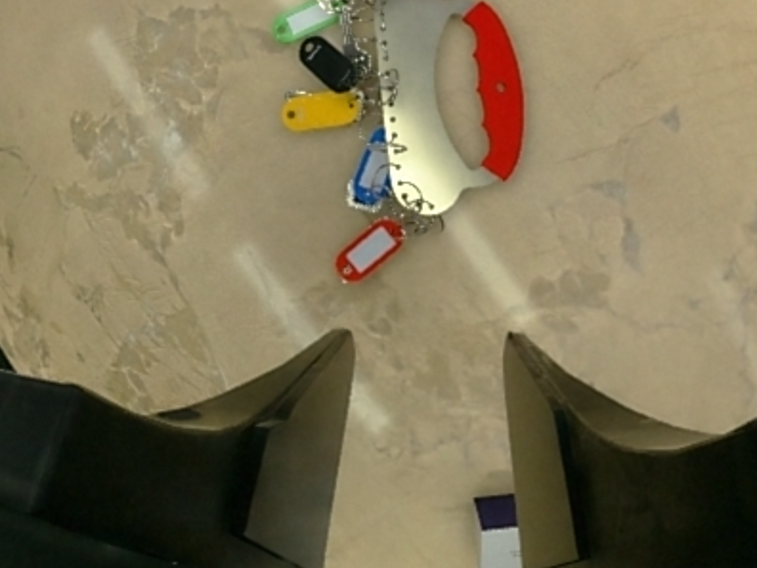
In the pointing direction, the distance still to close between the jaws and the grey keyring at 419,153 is 171 mm.
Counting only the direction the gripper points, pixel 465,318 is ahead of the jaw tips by 110 mm.
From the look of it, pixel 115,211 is 306 mm from the camera.
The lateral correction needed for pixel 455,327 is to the right.
